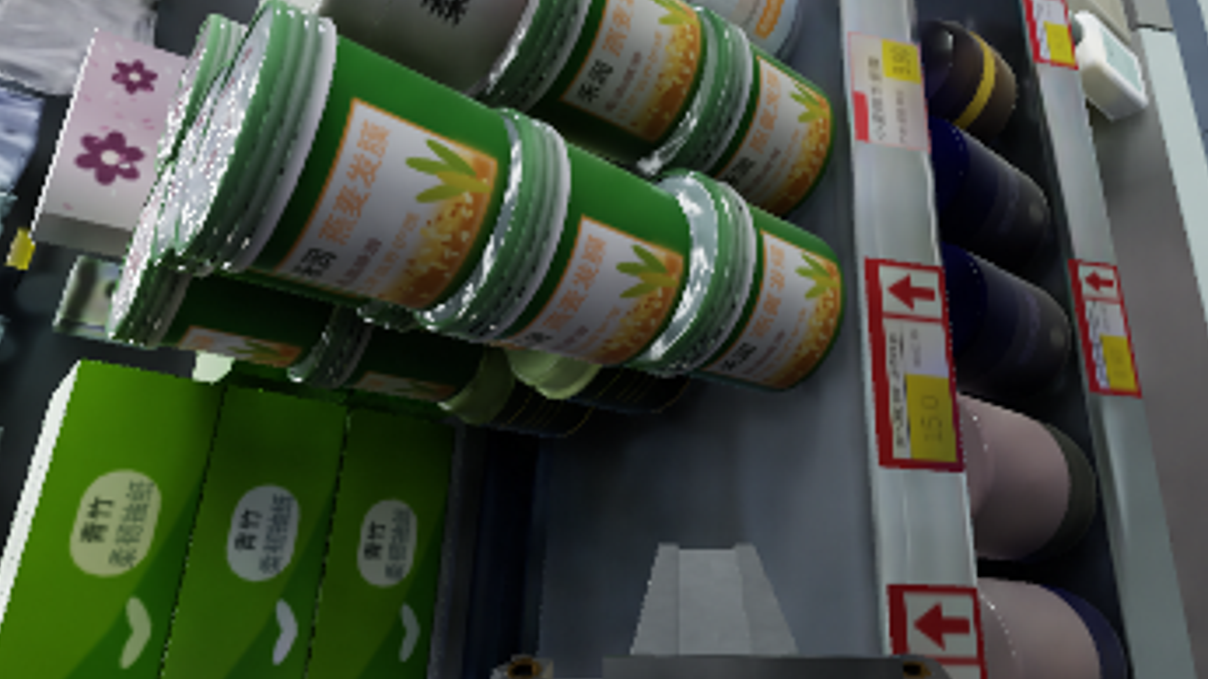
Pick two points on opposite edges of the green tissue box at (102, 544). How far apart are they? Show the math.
Real size ≈ 10.0 cm
Edges: (14, 524), (185, 563)
Size in the image = √((185 - 14)² + (563 - 524)²) = 175 px
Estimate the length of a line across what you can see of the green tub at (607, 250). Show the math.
Real size ≈ 8.4 cm
Edges: (574, 359), (638, 178)
Size in the image = √((638 - 574)² + (359 - 178)²) = 192 px
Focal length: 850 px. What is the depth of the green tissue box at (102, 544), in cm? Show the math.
Depth = focal length · real size / size in the image = 850 · 10.0 / 175 = 48.6 cm
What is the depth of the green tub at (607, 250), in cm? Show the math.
Depth = focal length · real size / size in the image = 850 · 8.4 / 192 = 37.2 cm
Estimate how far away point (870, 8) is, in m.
0.492
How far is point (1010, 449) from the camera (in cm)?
51.9
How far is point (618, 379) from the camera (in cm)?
47.1
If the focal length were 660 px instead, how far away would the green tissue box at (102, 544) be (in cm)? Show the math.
Depth = focal length · real size / size in the image = 660 · 10.0 / 175 = 37.7 cm
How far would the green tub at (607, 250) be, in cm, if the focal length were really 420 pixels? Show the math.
Depth = focal length · real size / size in the image = 420 · 8.4 / 192 = 18.4 cm
